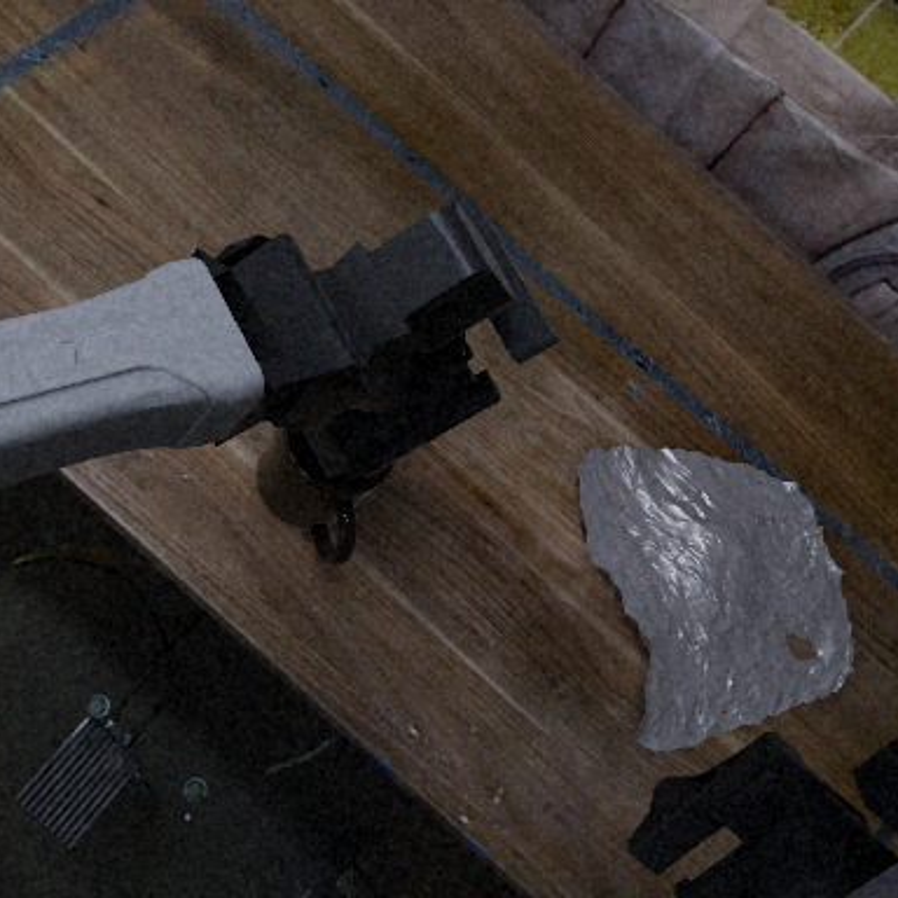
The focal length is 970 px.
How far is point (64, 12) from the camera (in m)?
0.897
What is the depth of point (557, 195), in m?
1.006
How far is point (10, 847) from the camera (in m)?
1.404
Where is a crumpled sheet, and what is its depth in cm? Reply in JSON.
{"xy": [728, 595], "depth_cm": 89.2}
